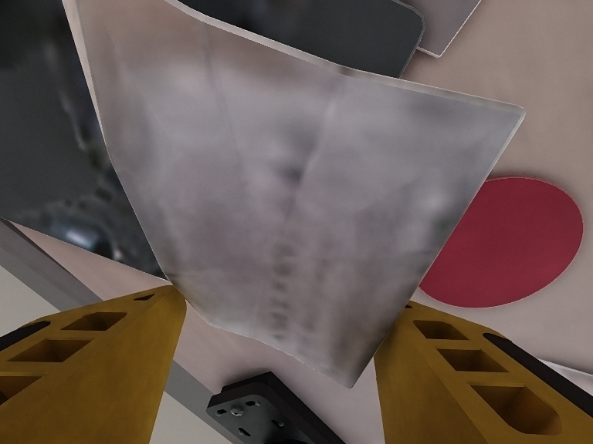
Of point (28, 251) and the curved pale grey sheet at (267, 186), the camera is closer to the curved pale grey sheet at (267, 186).
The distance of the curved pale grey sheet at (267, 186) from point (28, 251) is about 645 millimeters.
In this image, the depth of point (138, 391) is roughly 65 millimeters.
